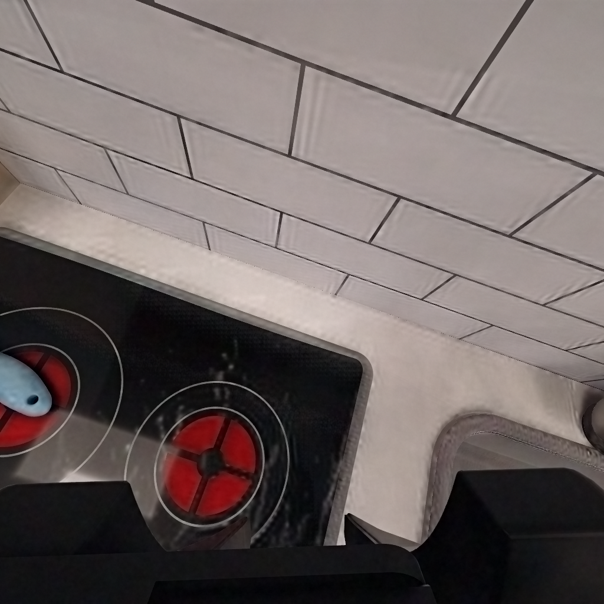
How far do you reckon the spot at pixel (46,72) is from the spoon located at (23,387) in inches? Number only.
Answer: 6.1
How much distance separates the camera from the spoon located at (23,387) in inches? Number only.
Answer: 6.7
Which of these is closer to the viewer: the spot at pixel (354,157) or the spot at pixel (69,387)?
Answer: spot at pixel (354,157)
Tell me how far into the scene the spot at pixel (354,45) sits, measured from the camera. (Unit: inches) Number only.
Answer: 3.5
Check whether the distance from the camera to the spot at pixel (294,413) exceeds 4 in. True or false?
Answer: True
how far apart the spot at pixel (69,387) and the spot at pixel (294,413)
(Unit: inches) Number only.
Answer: 5.2
